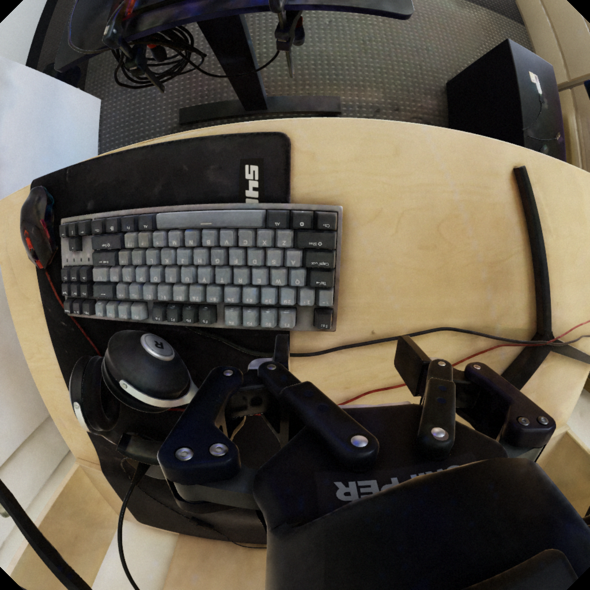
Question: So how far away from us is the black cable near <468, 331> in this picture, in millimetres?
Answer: 322 mm

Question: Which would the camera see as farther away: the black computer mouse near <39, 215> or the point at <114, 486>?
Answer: the point at <114, 486>

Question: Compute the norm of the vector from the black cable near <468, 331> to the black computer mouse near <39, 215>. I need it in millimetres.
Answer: 609 mm

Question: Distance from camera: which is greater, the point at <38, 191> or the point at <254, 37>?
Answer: the point at <254, 37>

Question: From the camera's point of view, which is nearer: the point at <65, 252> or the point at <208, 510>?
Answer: the point at <208, 510>

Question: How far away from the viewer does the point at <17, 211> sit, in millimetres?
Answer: 274 mm

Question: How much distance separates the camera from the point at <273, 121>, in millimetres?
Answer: 258 mm

